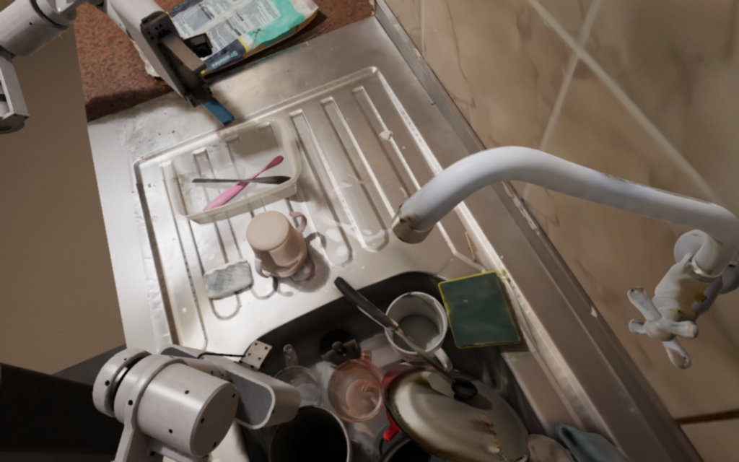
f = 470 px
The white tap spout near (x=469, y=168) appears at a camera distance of 25.4 centimetres.
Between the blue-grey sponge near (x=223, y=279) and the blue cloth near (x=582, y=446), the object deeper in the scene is the blue-grey sponge.
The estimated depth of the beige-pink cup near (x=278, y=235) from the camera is 68.3 centimetres.
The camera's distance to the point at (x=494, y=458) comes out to 58.1 centimetres.
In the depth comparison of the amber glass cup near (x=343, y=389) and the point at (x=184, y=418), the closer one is the point at (x=184, y=418).
